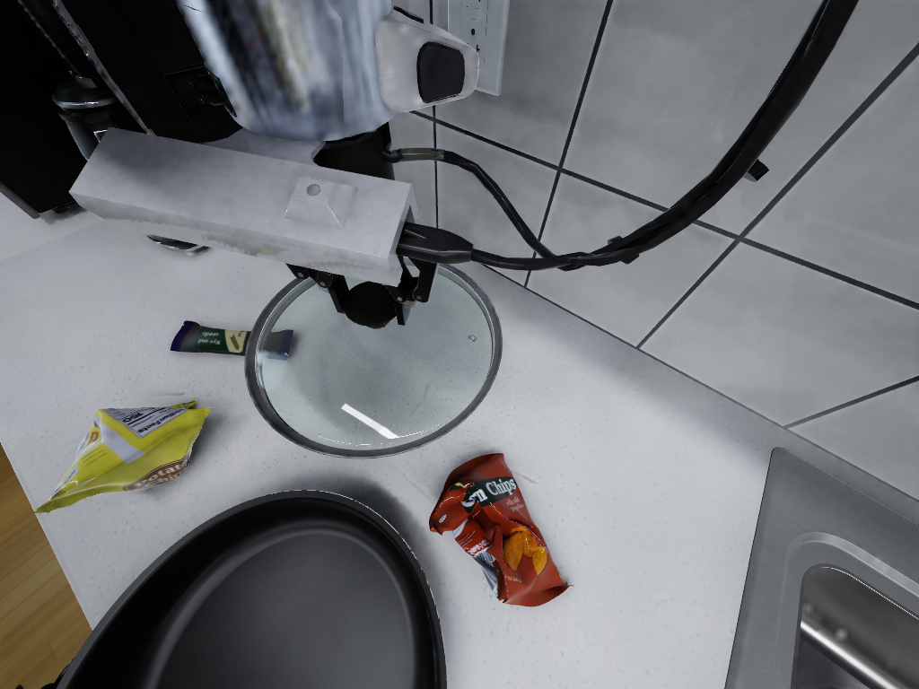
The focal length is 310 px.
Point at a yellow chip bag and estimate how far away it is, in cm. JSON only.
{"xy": [110, 460], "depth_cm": 28.4}
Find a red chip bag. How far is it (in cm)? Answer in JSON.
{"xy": [500, 549], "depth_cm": 27.1}
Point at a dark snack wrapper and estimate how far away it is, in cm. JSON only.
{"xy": [188, 342], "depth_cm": 43.9}
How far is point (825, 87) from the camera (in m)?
0.22
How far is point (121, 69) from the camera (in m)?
0.38
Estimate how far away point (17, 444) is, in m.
0.36
